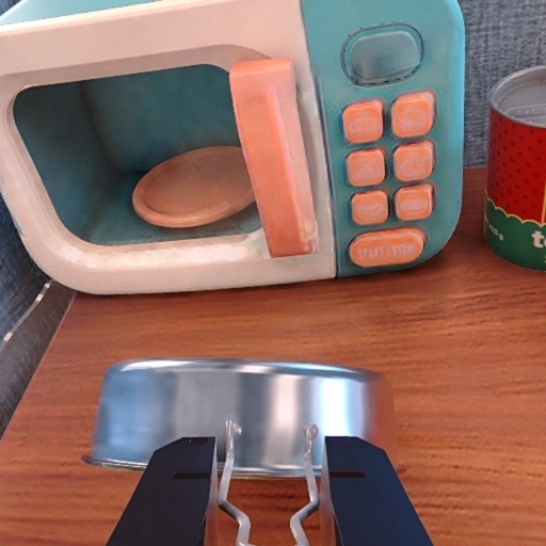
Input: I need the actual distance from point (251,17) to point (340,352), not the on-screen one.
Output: 153 mm
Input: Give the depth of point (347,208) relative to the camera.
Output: 305 mm
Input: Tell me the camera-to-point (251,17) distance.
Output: 250 mm
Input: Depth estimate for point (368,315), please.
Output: 312 mm
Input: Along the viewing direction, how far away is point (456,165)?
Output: 289 mm
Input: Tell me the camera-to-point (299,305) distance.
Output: 326 mm
